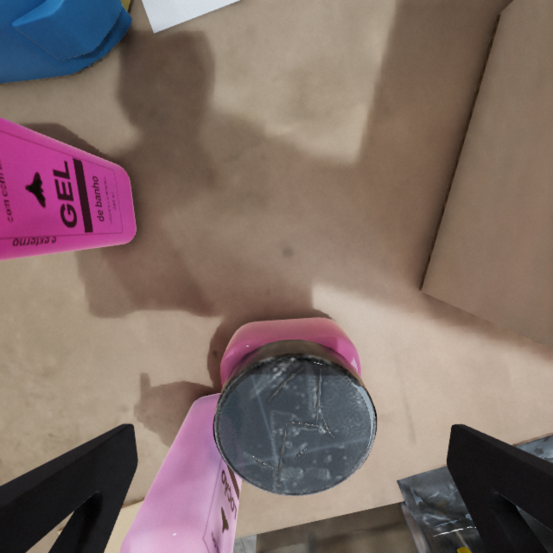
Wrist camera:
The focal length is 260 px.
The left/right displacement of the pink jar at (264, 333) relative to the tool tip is 0.5 in left.
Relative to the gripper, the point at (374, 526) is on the right.
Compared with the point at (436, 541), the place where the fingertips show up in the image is higher.
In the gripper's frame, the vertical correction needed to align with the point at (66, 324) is 0.6 in down.
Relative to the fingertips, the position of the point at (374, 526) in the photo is lower.
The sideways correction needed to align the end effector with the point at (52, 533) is 8.3 in left.
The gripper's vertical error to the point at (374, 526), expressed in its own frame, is 11.7 in down.
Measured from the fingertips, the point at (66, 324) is 8.3 in away.
